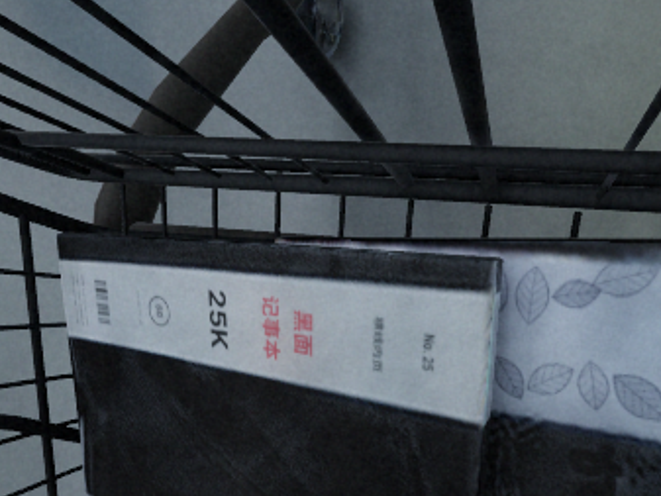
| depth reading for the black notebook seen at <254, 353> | 18 cm |
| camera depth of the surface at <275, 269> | 17 cm |
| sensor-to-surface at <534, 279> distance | 15 cm |
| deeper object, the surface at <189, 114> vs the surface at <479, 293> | the surface at <189, 114> |
